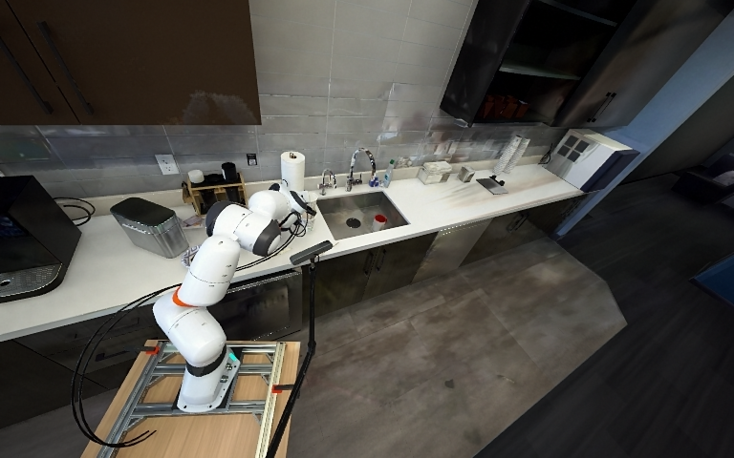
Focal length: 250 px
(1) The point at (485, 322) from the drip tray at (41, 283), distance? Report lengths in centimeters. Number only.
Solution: 276.1
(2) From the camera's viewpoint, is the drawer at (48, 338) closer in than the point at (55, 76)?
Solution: nope
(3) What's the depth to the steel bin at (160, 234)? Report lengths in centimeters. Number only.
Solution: 107.0
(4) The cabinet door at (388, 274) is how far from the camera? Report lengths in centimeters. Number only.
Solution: 191.3
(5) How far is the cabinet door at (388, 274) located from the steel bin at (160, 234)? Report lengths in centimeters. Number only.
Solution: 140.0
